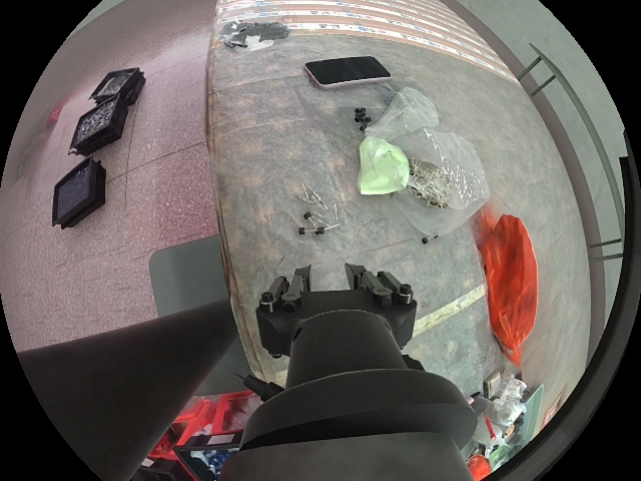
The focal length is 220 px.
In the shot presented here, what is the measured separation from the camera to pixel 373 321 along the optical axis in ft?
0.281

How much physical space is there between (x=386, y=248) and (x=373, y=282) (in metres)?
0.159

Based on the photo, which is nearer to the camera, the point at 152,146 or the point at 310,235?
the point at 310,235

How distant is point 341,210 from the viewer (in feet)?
0.934

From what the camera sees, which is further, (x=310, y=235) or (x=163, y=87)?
(x=163, y=87)

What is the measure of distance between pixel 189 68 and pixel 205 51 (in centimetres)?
23.3

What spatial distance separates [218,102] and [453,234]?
42.8 centimetres

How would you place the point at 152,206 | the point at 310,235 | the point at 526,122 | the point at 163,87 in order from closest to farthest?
the point at 310,235 → the point at 526,122 → the point at 152,206 → the point at 163,87

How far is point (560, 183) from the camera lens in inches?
17.47

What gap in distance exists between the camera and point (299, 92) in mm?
310

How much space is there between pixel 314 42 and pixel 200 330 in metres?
0.593

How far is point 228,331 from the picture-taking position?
0.422m

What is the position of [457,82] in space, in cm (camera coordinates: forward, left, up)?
(40.0, -35.4, 40.8)

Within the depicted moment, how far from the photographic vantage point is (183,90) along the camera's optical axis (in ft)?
3.506

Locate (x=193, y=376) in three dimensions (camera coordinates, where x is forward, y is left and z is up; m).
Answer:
(0.214, 0.160, -0.171)

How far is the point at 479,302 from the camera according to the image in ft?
0.977

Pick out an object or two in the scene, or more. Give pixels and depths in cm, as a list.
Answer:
- black crate [91, 177]: 76.3 cm
- clear bag [462, 170]: 20.9 cm
- phone [333, 72]: 31.7 cm
- red plastic bag [507, 272]: 27.8 cm

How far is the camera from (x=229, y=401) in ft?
2.720
